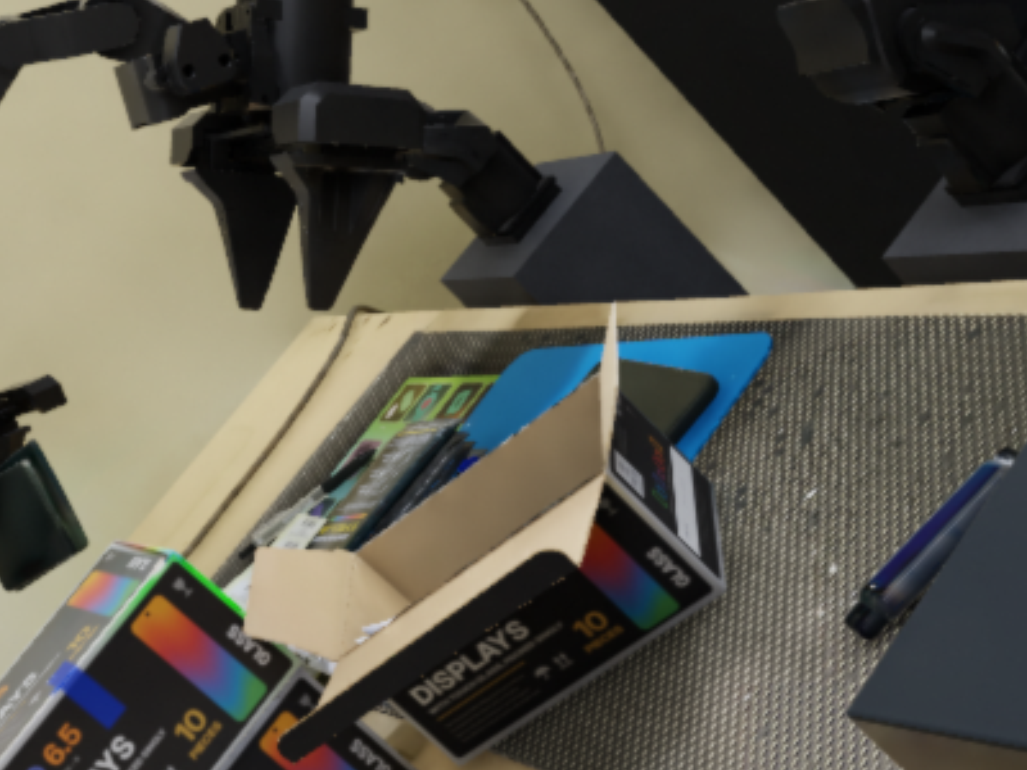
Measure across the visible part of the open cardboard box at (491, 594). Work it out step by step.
Physical span ~ 14.2 cm
Opposite edges: (427, 498), (561, 700)
Apparent span = sqrt((561 - 427)**2 + (700 - 498)**2) = 242 px
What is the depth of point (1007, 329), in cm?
108.3
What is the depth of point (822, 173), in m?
2.45
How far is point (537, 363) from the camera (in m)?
1.51
